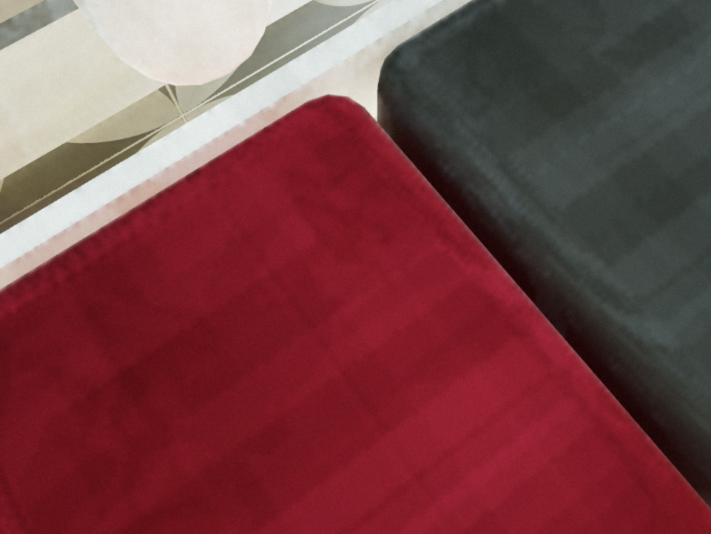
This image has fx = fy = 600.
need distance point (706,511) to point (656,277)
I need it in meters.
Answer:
0.086
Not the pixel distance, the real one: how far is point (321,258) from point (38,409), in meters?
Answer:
0.120
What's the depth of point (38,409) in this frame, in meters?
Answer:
0.223
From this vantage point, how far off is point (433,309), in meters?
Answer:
0.232
